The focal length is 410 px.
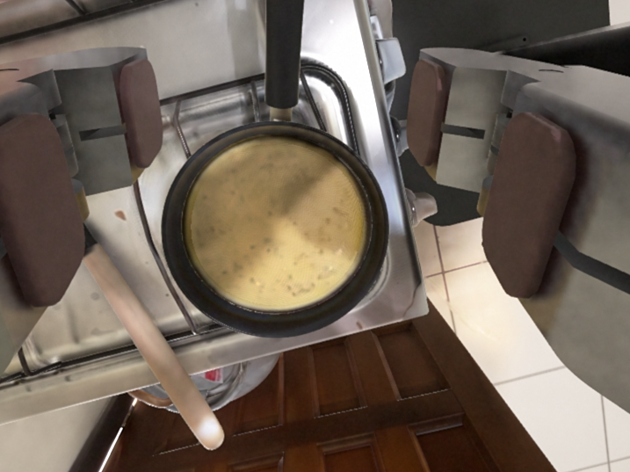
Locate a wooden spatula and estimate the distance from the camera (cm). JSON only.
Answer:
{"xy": [136, 326], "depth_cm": 30.8}

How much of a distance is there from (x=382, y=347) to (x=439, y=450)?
12.14 inches

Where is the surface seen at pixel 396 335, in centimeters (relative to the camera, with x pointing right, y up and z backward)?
(20.6, -24.8, -107.1)

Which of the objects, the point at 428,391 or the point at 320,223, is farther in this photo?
the point at 428,391

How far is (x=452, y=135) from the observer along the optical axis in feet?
0.36

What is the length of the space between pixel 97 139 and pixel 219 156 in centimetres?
14.3

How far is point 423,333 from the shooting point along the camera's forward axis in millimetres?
1033

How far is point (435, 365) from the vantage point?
0.93 metres

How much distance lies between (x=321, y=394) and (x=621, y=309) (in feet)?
3.07

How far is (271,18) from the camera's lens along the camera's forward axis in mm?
183

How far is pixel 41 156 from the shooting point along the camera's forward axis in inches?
2.48

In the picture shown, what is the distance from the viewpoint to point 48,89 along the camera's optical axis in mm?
82

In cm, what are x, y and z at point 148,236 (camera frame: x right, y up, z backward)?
(-11.3, 0.1, -27.2)

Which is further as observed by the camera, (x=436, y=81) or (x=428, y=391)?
(x=428, y=391)

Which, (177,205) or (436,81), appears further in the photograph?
(177,205)

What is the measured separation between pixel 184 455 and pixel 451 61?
90.4 centimetres

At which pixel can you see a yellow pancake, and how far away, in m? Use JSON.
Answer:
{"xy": [311, 226], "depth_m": 0.264}

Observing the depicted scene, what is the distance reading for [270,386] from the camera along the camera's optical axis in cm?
98.4

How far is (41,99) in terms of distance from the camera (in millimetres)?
68
